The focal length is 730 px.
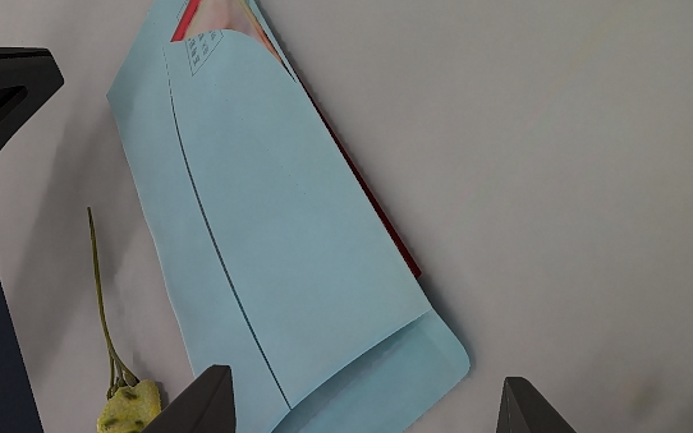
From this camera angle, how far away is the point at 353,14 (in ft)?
0.79

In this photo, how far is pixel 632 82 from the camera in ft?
0.56

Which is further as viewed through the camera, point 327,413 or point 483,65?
point 327,413

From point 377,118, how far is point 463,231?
5.0cm

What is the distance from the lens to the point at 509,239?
19.2 centimetres

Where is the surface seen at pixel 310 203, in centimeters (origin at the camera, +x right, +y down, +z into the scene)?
(-1.2, -0.4, 23.4)

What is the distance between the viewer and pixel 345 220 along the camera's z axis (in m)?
0.22

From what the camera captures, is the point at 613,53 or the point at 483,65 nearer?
the point at 613,53

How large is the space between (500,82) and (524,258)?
48 millimetres

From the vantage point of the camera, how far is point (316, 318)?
0.22m

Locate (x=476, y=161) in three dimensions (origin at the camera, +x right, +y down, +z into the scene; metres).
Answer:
(0.036, -0.015, 0.201)

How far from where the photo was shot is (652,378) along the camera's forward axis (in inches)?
6.40

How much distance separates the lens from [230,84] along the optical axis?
0.28m

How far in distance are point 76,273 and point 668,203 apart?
31.9cm

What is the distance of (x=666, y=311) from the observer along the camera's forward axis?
0.16 m

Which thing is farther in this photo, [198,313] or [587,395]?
[198,313]

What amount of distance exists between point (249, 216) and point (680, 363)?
0.464ft
